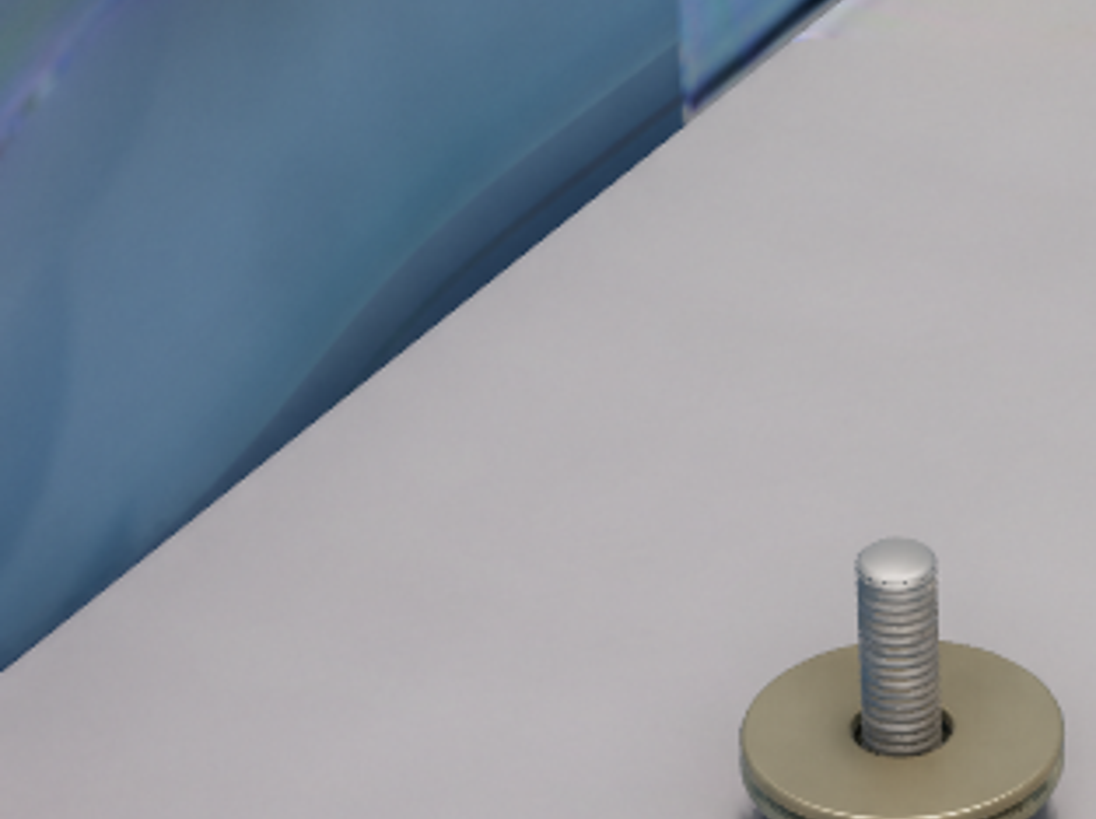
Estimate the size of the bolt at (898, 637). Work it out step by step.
Actual size ≈ 2.3 cm
Edge pixels: (895, 536), (903, 755)
Size in the image = √((903 − 895)² + (755 − 536)²) = 219 px
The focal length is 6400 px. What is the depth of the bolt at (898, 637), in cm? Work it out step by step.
Depth = focal length × actual size ÷ size in the image = 6400 × 2.3 ÷ 219 = 67.2 cm
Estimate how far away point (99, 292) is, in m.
0.678
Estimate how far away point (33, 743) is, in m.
0.662
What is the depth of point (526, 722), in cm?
66.2
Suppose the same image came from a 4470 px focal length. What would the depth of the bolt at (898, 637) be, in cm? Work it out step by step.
Depth = focal length × actual size ÷ size in the image = 4470 × 2.3 ÷ 219 = 46.9 cm
